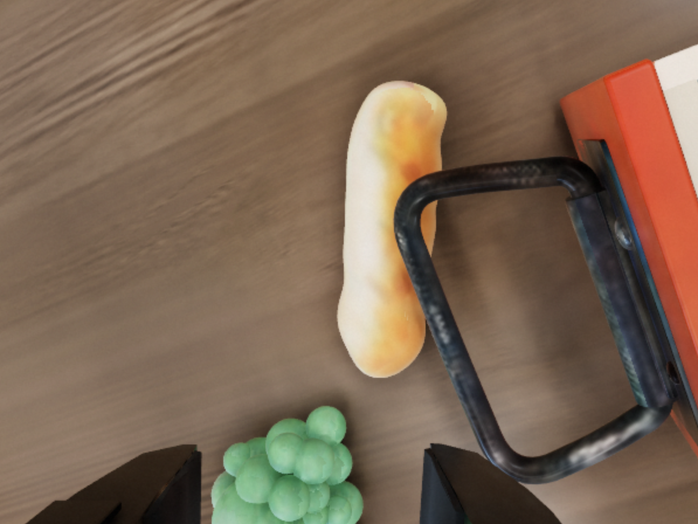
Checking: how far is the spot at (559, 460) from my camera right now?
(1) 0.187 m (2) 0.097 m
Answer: 1
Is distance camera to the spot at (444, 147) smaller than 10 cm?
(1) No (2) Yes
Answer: 1
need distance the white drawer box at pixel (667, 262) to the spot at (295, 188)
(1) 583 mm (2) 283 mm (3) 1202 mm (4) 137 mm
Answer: 4
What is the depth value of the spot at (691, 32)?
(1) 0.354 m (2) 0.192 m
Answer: 2
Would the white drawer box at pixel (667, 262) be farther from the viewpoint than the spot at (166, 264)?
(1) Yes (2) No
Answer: 2
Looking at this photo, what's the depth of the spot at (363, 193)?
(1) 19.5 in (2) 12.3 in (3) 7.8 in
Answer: 3
